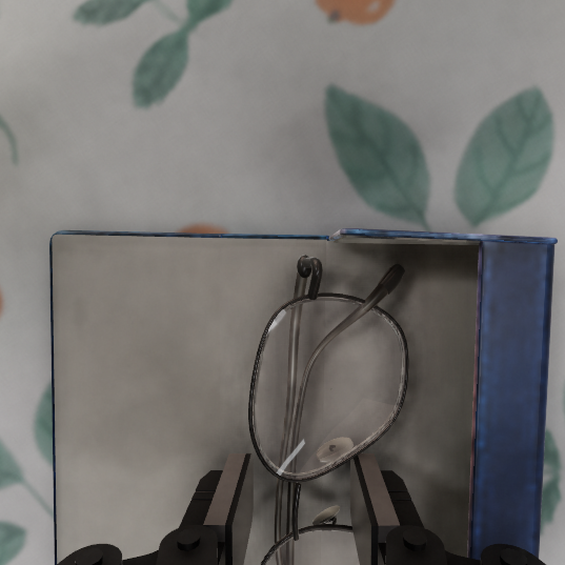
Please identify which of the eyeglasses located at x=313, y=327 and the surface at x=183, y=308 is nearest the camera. the eyeglasses located at x=313, y=327
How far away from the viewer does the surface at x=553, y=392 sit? 14.7 centimetres
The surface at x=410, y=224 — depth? 14.4 centimetres
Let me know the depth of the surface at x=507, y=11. 13.6 centimetres
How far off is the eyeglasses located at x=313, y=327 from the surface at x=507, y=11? 11.5 centimetres
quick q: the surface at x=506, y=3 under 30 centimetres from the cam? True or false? true
